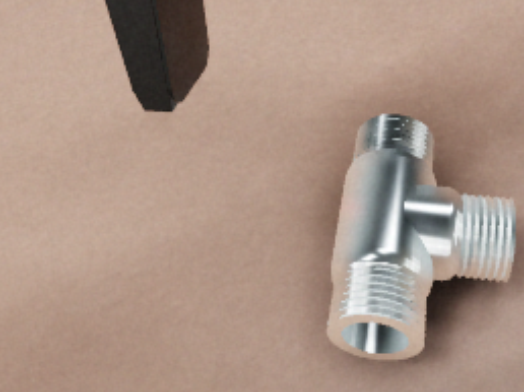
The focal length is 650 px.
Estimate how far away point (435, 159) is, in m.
0.183
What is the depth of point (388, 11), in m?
0.232
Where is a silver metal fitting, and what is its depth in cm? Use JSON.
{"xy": [409, 234], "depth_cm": 14.0}
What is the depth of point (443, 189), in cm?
14.7
